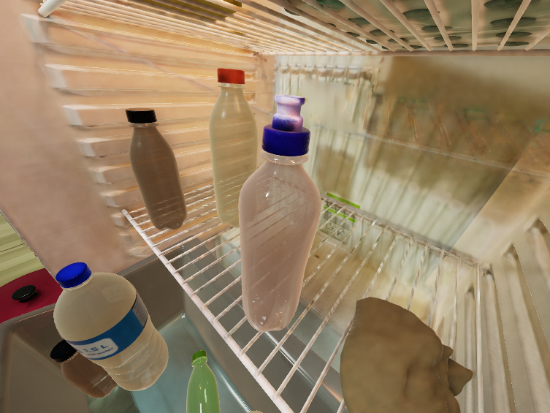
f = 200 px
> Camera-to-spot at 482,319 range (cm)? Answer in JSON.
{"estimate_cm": 24.5}
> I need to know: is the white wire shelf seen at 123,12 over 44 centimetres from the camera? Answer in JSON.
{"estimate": false}
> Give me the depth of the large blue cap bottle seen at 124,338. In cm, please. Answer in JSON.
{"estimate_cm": 30.4}
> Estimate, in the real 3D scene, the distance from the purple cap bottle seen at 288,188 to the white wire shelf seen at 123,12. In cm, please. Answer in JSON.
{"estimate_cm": 26.1}
